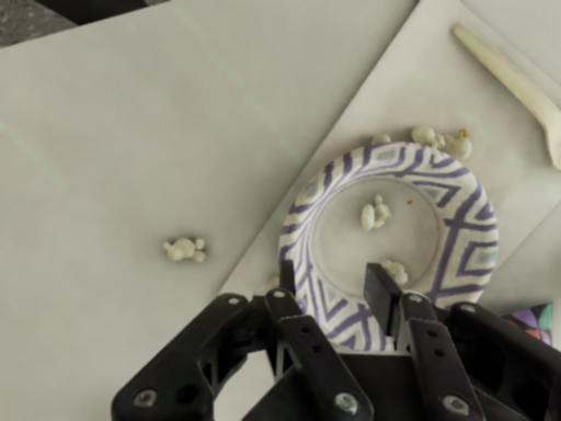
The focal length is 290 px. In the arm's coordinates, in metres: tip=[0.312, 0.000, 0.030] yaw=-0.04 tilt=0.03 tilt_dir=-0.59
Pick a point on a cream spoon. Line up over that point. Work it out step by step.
Cream spoon: at (550, 120)
Spot straight below the gripper: (313, 239)
Offset right in the picture ≈ 0.155 m
Offset up in the picture ≈ 0.095 m
Picture right, in the arm's axes = (cos(yaw), sin(yaw)) = (cos(-0.04), sin(-0.04)) = (0.999, -0.040)
Picture up, in the arm's axes = (-sin(yaw), cos(yaw)) = (0.040, 0.999)
Move = offset right × picture right + offset up × picture up = 0.155 × (0.999, -0.040) + 0.095 × (0.040, 0.999) = (0.159, 0.089) m
New position = tip + move = (0.312, 0.000) + (0.159, 0.089) = (0.471, 0.089) m
Length of the move = √(0.159² + 0.089²) = 0.182 m
Lined up already (within 0.02 m)? 0.182 ≥ 0.02, so no
